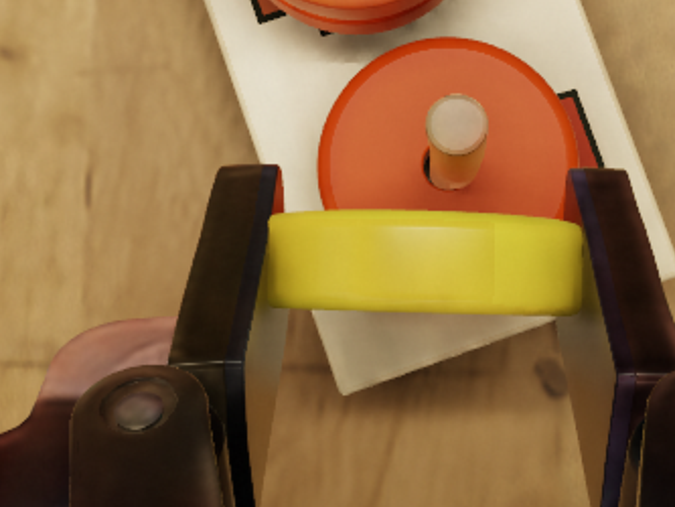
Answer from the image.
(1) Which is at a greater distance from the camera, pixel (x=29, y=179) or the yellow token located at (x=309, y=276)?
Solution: pixel (x=29, y=179)
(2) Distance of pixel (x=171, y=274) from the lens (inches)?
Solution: 7.9 inches
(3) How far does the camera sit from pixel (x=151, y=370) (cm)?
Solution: 11.1 centimetres
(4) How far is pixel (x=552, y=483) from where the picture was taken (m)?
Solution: 0.196 metres
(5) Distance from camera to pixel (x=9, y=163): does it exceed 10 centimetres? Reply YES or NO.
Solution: YES
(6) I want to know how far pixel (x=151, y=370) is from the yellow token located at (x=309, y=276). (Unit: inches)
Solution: 0.9 inches
